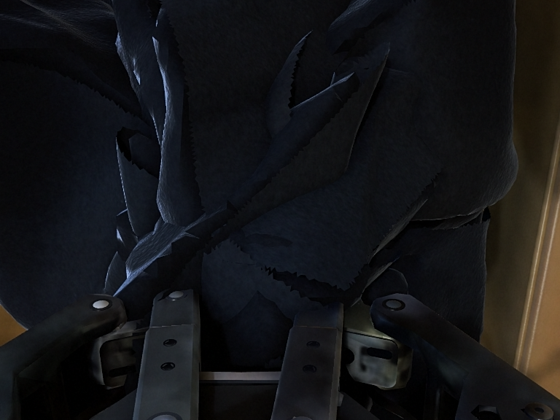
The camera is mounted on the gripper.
- measured depth of the surface at (189,51): 18.4 centimetres.
- the surface at (444,91) or the surface at (540,173) nearer camera: The surface at (444,91).
- the surface at (46,265) depth value: 26.4 centimetres.
- depth excess of the surface at (476,0) over the surface at (332,104): 3.3 centimetres.
- the surface at (16,266) depth: 26.5 centimetres.
